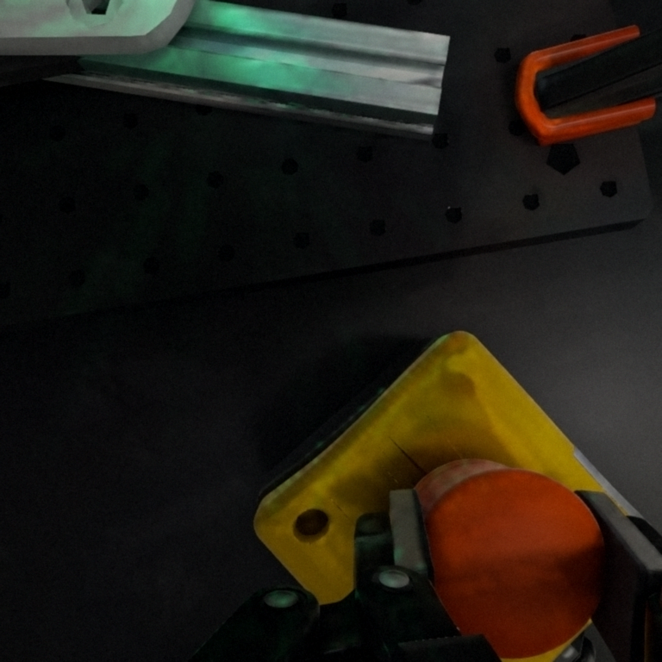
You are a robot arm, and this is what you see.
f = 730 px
Depth to the spot at (246, 53), please. In millimetres, please.
228 mm

How far is the spot at (555, 394) from where the picture was taken (millimetres)?
245 mm

What distance separates the spot at (600, 126) from the camera (millimetres)?
229 mm

Compute the norm of the vector from the spot at (600, 126) to the spot at (104, 51). In millimetres, please.
155 mm

The spot at (439, 381) is how far from the spot at (436, 179) (millimetres)?
87 mm

Tell which is farther away: the spot at (104, 51) or the spot at (439, 381).
The spot at (104, 51)

Give the 3D distance separating the spot at (246, 53) and the spot at (474, 296). In millimetres, please.
108 mm

Along the viewing direction, how far away is the spot at (436, 179) (millimetres)?
240 mm

